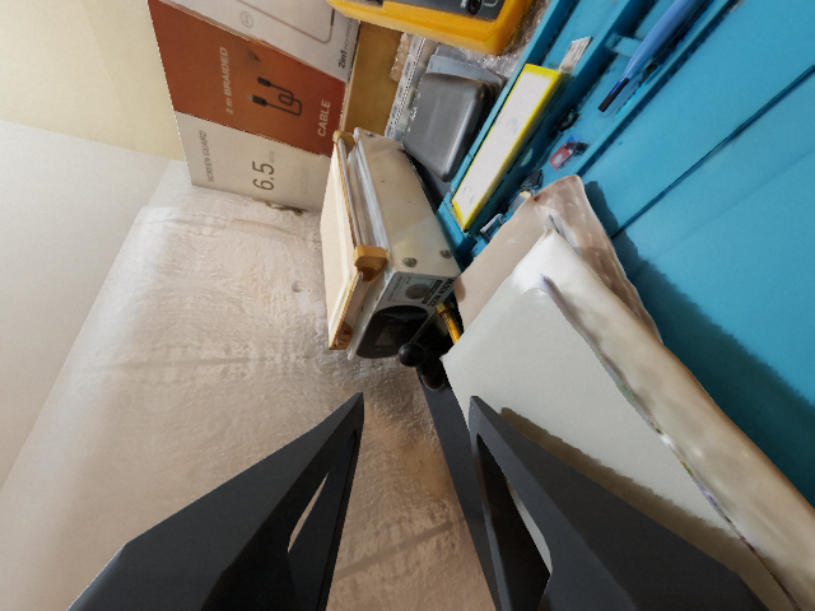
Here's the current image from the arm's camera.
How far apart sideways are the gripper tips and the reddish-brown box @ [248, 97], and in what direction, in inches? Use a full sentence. The arm's lateral step to align the jaws with the reddish-brown box @ [248, 97] is 8.1 inches to the left.
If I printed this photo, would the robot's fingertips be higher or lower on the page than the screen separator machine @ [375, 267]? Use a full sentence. In the photo, the robot's fingertips appear lower than the screen separator machine @ [375, 267].
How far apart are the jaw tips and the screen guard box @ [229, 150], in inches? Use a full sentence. The distance separating the screen guard box @ [229, 150] from the fingertips is 16.7 inches.
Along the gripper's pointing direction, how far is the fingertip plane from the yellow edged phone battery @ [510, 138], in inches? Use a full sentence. In the pointing direction, the distance still to close between the jaws and the yellow edged phone battery @ [510, 138] is 3.7 inches.
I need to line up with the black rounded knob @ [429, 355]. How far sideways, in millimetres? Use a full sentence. The off-center distance of the black rounded knob @ [429, 355] from the gripper centerline is 14 millimetres to the right.
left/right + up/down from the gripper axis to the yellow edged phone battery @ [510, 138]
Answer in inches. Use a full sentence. The in-plane displacement from the gripper axis to the yellow edged phone battery @ [510, 138] amounts to 2.2 inches to the right and 4.8 inches up.
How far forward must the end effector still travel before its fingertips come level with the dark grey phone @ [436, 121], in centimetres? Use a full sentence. For the fingertips to be even with the dark grey phone @ [436, 121], the arm must advance 18.0 centimetres.
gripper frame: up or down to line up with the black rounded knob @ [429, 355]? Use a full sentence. In the gripper frame, the vertical direction toward the black rounded knob @ [429, 355] is down.
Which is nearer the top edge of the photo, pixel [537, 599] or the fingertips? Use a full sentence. The fingertips are closer to the top edge than pixel [537, 599].
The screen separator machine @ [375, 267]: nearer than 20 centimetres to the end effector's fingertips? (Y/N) Y
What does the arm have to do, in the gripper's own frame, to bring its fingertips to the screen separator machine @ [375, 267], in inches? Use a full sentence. The fingertips will meet the screen separator machine @ [375, 267] after a gripper-frame move of 1.2 inches to the left, 1.7 inches up and 3.4 inches forward.
